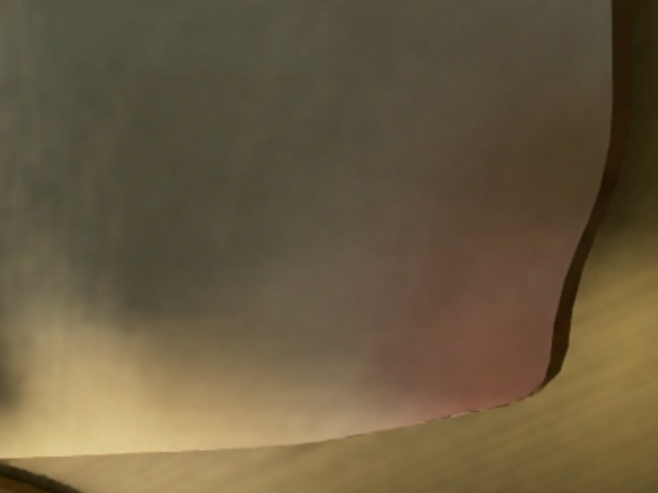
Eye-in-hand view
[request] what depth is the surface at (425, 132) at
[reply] 9.8 centimeters
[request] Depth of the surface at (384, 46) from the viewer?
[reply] 9.4 centimeters
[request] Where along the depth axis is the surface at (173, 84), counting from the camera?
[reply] 9.6 centimeters
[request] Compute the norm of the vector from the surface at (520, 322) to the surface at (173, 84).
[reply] 5.1 centimeters
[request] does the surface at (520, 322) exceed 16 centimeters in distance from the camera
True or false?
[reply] False
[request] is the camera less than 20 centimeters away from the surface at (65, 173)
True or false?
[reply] True
